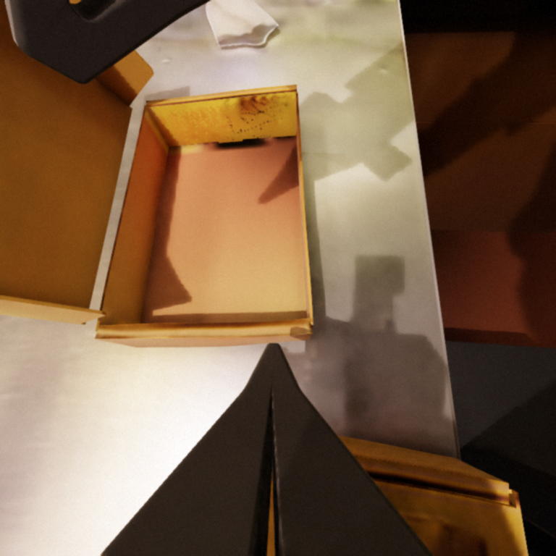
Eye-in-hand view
Q1. At what distance from the camera does the white crumpled paper at pixel 226,27 appear?
A1. About 28.1 cm

Q2. How far into the scene is the point at 267,127, counting from the camera?
A2. About 22.5 cm

Q3. Looking at this photo, what's the depth of the point at 380,155?
A3. About 23.0 cm

Q4. does the point at 68,102 sit closer to the lens than the point at 534,419 does
Return a boolean.
A4. True

Q5. Which of the point at 261,249 or the point at 256,72 is the shorter distance from the camera?
A5. The point at 261,249

Q6. What is the distance between the camera and the point at 339,276?
A6. About 19.5 cm

Q7. What is the direct line distance between the point at 267,127 and the white crumpled paper at pixel 226,27?
A7. About 15.6 cm

Q8. How far do you reckon the point at 380,155 is from the point at 339,276?
A8. About 11.9 cm

